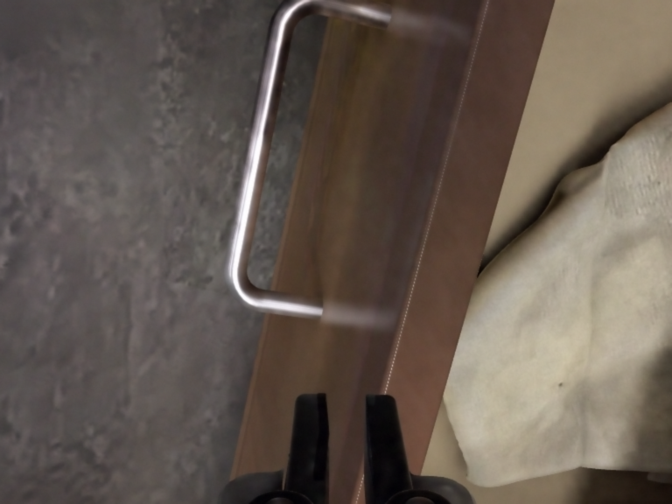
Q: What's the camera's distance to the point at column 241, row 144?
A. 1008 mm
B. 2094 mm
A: A. 1008 mm
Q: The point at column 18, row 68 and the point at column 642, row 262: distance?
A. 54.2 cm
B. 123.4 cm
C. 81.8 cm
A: C. 81.8 cm
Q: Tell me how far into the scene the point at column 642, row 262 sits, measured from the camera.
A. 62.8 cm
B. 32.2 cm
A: B. 32.2 cm
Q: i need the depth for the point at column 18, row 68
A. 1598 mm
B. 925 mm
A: B. 925 mm
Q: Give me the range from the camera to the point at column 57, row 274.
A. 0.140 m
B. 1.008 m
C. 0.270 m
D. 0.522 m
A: B. 1.008 m
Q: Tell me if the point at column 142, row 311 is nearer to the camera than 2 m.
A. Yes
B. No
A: A. Yes
